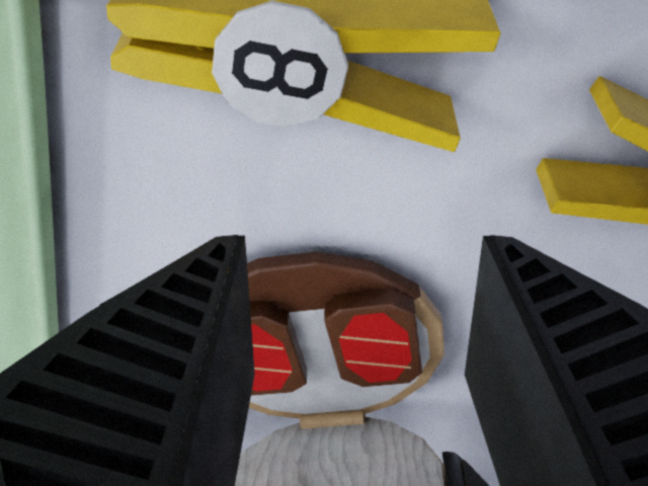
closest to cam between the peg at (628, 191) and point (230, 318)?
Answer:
point (230, 318)
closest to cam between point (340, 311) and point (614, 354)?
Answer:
point (614, 354)
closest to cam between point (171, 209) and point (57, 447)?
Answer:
point (57, 447)
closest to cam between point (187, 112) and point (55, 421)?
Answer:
point (55, 421)
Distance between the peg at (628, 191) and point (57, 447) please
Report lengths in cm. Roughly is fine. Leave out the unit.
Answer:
14
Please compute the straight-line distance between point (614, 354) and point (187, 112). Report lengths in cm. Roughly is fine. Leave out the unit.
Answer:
12
